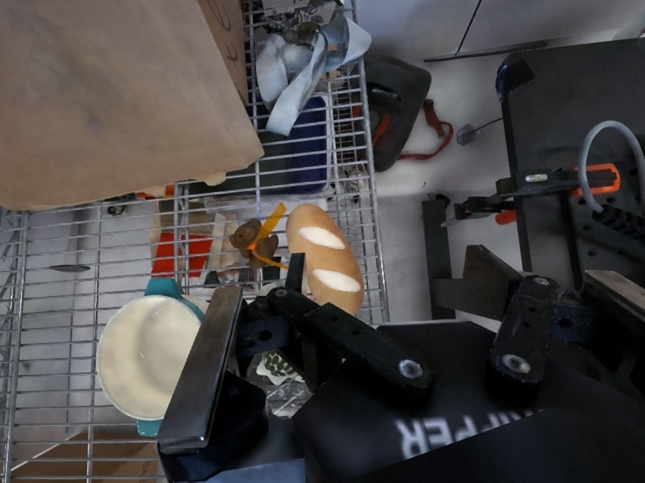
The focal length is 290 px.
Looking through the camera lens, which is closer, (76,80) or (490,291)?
(490,291)

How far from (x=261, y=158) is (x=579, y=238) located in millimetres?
361

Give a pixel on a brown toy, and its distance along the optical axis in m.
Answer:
(259, 254), 0.345 m

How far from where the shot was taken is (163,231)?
0.52 metres

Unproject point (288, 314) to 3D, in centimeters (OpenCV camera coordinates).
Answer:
(-1.2, 2.5, 10.1)

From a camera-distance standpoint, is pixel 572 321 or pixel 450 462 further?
pixel 572 321

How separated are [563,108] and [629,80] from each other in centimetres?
7.2

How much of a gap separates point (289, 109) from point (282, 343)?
339 millimetres

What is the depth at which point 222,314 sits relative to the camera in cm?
9.6

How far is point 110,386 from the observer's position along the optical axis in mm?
310

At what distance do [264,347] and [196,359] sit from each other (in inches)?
1.46

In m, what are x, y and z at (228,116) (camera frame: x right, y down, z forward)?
(-0.101, -0.136, 0.315)

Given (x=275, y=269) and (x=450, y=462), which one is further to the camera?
(x=275, y=269)

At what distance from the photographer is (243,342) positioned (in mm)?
110

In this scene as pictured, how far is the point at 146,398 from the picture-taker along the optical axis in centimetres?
32.8

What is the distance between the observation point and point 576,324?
0.11m

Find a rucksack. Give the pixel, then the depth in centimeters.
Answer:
[396,85], 97.9 centimeters

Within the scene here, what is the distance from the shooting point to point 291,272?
0.441 ft

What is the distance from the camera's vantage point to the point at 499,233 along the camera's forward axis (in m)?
1.01

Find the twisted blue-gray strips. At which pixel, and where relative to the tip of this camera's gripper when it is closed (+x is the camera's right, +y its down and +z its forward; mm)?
[298,92], offset (-65, -200, 203)
